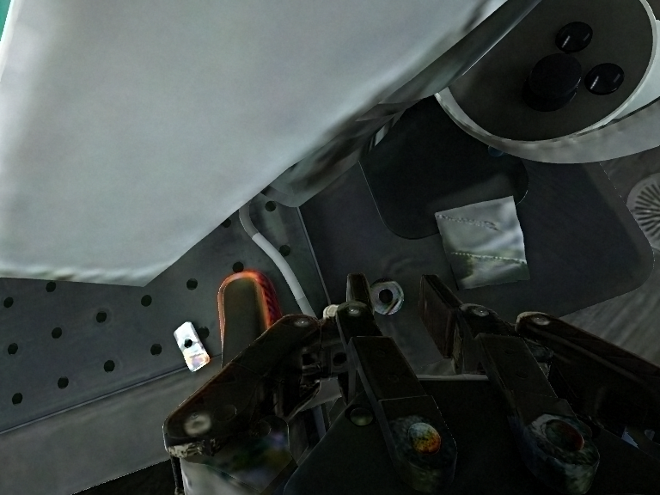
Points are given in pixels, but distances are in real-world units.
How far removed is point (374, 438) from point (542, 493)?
0.03 m

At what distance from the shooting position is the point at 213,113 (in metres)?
0.04

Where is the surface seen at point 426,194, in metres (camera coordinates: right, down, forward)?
(0.052, -0.029, 0.193)

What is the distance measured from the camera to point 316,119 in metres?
0.04

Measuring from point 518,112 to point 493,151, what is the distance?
0.240 feet

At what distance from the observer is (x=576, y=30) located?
0.383ft

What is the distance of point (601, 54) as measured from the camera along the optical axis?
0.12m

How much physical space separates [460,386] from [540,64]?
0.332 feet

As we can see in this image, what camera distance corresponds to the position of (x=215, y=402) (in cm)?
8.3

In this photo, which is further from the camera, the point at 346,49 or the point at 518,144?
the point at 518,144

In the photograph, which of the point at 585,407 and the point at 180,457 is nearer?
the point at 180,457

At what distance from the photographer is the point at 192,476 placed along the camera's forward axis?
0.07 m

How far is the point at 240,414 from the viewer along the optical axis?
80mm

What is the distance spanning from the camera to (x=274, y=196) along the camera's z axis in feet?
0.23

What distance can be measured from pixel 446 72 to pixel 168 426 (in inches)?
3.38

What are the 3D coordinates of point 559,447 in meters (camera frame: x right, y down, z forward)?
(0.042, 0.037, 0.066)

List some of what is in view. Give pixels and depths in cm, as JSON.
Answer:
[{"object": "washer", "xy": [397, 290], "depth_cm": 18.3}, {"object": "small white block", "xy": [183, 333], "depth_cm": 17.4}, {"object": "small packet", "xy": [476, 235], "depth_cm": 18.4}]
